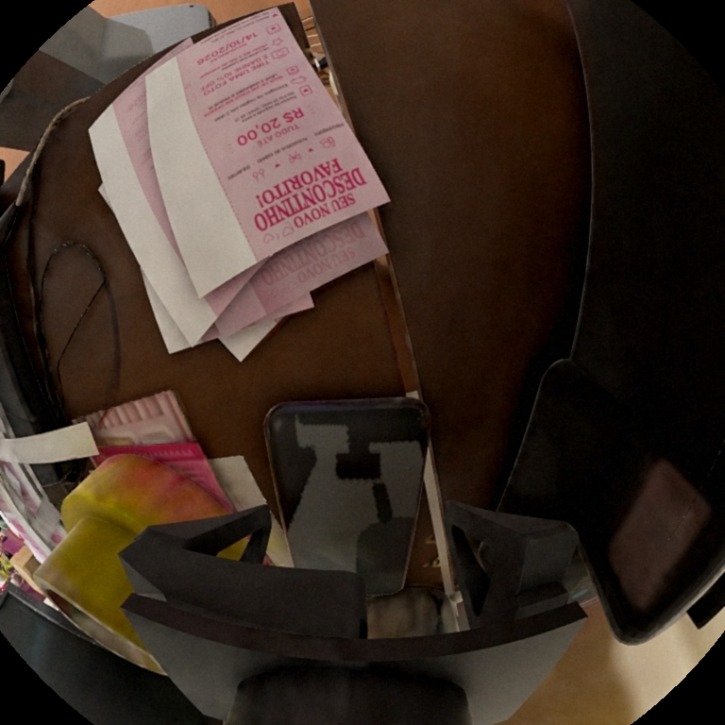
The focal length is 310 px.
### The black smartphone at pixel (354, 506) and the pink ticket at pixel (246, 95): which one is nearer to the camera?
The pink ticket.

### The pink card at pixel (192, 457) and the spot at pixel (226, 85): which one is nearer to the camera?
The spot at pixel (226, 85).

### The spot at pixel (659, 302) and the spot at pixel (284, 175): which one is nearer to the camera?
The spot at pixel (659, 302).

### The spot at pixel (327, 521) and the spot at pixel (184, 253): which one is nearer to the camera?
The spot at pixel (184, 253).

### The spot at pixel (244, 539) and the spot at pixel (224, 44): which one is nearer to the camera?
The spot at pixel (224, 44).

